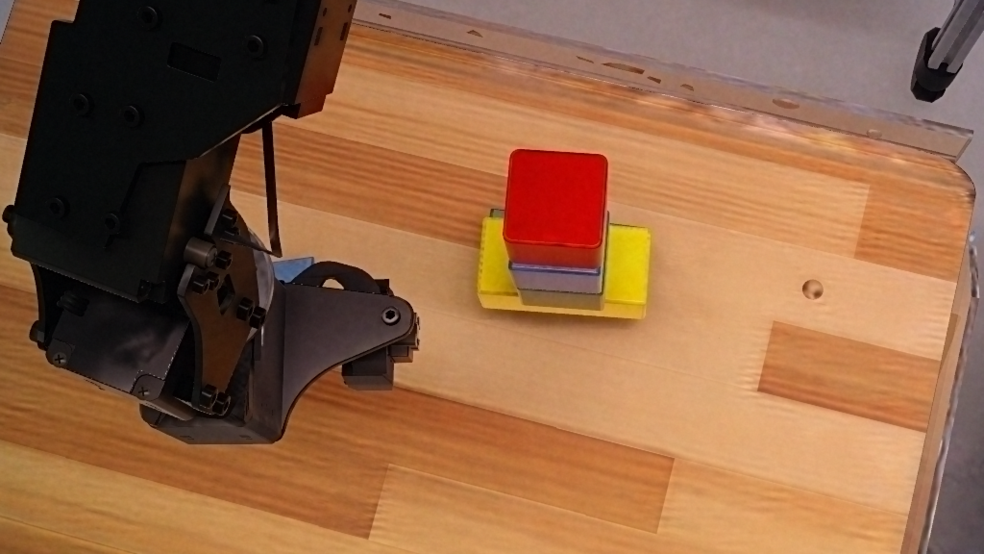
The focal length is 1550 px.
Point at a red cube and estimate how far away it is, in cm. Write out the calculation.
Location: (564, 234)
Edges: (505, 205), (606, 212)
Apparent size = sqrt((606 - 505)^2 + (212 - 205)^2) = 101 px
Real size: about 3.0 cm
Depth = focal length * real size / apparent size = 1550 * 3.0 / 101 = 46.0 cm
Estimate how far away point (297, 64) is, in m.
0.307
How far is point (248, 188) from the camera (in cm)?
62.0
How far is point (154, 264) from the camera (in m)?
0.323
